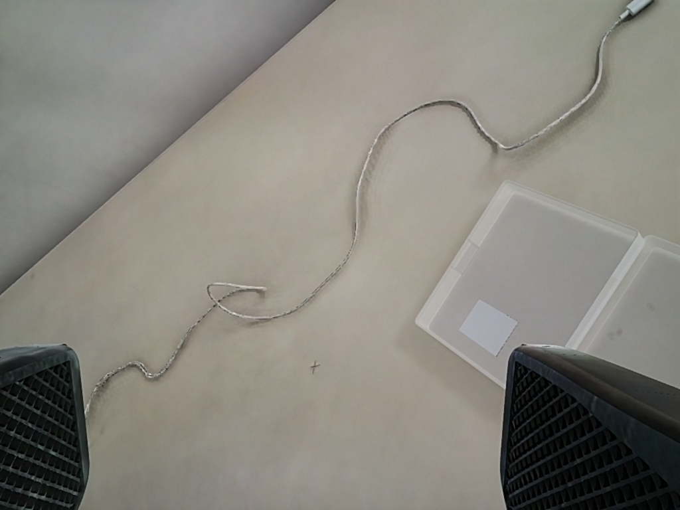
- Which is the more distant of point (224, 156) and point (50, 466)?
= point (224, 156)
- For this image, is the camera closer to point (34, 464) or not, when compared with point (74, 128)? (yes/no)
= yes
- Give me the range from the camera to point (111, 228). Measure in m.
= 0.759
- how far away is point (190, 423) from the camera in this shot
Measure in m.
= 0.498
